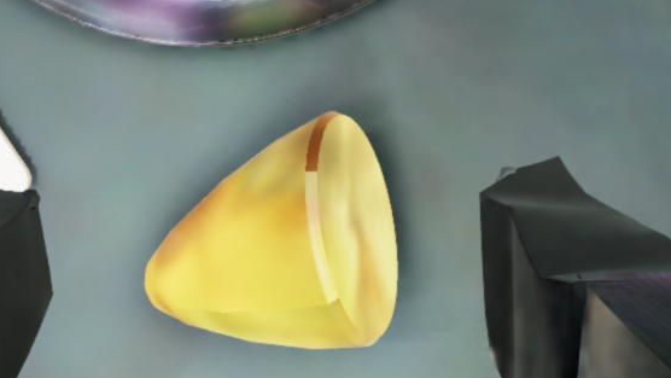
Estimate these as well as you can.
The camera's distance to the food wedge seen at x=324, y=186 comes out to 16.6 centimeters.
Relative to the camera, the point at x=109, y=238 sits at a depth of 20.1 centimeters.
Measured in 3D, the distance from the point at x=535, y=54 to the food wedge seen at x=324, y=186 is 5.3 centimeters.
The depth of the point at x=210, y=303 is 17.6 centimeters.
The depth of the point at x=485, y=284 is 9.7 centimeters.
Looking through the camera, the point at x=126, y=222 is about 20.1 centimeters away.
